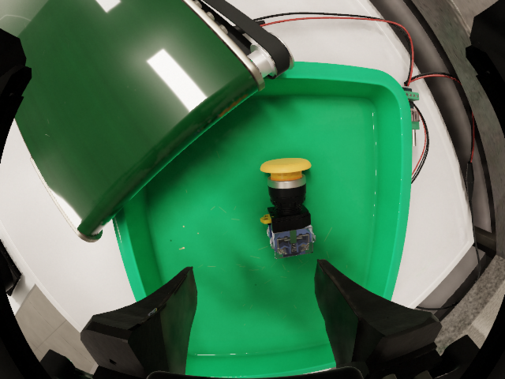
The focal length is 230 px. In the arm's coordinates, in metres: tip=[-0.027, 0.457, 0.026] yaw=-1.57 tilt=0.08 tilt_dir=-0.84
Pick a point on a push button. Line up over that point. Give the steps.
Push button: at (293, 221)
Spot straight below the gripper: (248, 227)
Offset right in the image ≈ 0.032 m
Offset up in the image ≈ 0.013 m
Image right, in the arm's axes = (cos(yaw), sin(yaw)) = (cos(-1.57), sin(-1.57)) = (0.001, -1.000)
Image up, in the arm's axes = (-sin(yaw), cos(yaw)) = (1.000, 0.001)
Move = offset right × image right + offset up × image up = 0.032 × (0.001, -1.000) + 0.013 × (1.000, 0.001) = (0.013, -0.032) m
New position = tip + move = (-0.027, 0.457) + (0.013, -0.032) = (-0.014, 0.425) m
Length of the move = √(0.013² + (-0.032)²) = 0.035 m
Lined up to begin with (within 0.02 m)? 0.035 ≥ 0.02, so no
